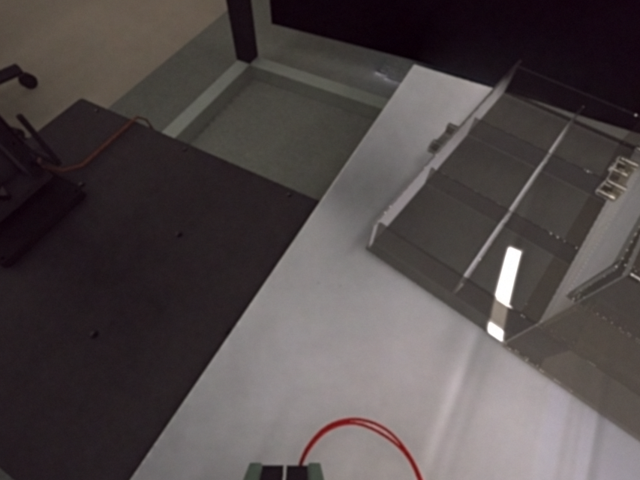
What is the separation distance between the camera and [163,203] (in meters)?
0.61

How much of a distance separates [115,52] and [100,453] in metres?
1.56

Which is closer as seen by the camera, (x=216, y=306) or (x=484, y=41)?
(x=216, y=306)

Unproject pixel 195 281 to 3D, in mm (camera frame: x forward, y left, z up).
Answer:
(537, 190, -63)

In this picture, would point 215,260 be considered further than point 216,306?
Yes

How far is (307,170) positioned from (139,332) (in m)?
0.77

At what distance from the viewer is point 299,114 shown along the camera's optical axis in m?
1.28

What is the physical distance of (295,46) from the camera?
1.49 m

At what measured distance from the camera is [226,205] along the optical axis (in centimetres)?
61.1

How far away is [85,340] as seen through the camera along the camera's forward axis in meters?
0.49

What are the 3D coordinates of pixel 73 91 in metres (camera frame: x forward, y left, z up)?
(1.317, 0.931, 0.560)

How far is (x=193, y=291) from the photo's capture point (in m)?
0.53

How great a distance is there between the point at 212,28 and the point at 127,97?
51.9 cm

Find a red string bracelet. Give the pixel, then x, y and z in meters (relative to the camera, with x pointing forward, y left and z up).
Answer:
(305,453), at (0.137, 0.006, -0.082)

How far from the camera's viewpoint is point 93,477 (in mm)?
407

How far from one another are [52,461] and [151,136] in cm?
54.1

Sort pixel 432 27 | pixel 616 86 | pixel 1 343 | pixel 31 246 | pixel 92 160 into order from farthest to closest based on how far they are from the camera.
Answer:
pixel 432 27 > pixel 616 86 > pixel 92 160 > pixel 31 246 > pixel 1 343

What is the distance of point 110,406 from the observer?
44.6 centimetres
